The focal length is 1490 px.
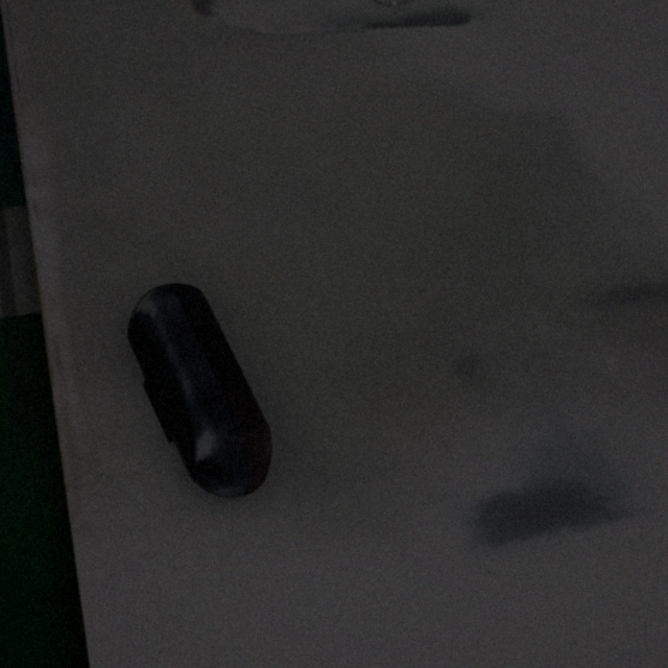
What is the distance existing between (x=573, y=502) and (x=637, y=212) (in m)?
0.106

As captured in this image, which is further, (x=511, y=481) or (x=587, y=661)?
(x=511, y=481)

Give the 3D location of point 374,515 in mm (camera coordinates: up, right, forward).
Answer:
(-48, 11, 397)

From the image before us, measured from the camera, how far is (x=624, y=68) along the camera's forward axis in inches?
19.58

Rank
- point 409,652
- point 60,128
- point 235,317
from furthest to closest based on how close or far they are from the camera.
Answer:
1. point 60,128
2. point 235,317
3. point 409,652

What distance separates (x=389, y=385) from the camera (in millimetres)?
420

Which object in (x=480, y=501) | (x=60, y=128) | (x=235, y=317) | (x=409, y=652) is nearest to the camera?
(x=409, y=652)

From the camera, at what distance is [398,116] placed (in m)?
0.478

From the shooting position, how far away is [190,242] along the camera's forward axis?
444 mm

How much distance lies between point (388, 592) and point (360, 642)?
0.016m

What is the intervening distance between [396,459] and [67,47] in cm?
18.2

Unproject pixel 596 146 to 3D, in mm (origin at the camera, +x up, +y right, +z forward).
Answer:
(60, 84, 477)

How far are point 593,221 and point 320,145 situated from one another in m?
0.088

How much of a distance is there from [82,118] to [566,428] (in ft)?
0.588

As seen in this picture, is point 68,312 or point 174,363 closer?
point 174,363

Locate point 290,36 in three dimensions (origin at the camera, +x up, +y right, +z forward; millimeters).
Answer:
(99, -14, 495)

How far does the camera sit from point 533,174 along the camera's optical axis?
18.43 inches

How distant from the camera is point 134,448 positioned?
1.323ft

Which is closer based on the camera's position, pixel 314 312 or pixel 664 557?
pixel 664 557

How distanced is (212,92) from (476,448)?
150 mm

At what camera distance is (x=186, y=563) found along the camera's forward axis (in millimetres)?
385

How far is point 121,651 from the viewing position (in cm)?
37.1

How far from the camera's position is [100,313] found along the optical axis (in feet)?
1.402
